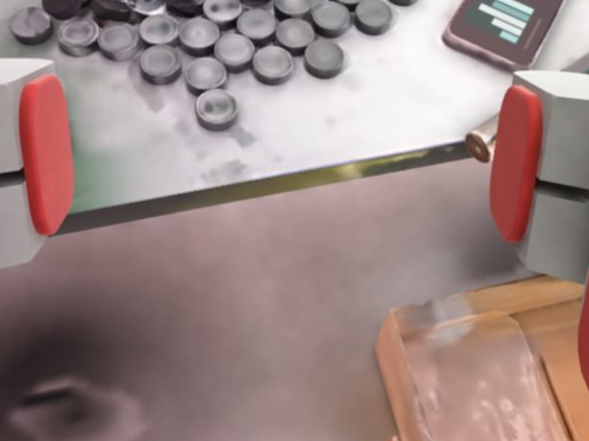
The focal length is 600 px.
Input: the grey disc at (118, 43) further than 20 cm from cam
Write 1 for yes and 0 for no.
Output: 1
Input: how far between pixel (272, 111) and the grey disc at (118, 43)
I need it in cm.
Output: I get 13.9 cm.
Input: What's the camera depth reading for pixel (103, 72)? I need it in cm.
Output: It's about 48.8 cm away.
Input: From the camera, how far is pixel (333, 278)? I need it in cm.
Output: Looks like 115.6 cm.
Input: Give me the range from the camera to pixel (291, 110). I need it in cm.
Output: 48.2 cm, roughly.
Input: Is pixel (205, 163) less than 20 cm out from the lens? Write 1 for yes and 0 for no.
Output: 0
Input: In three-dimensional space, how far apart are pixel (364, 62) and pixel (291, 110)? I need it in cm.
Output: I get 8.2 cm.
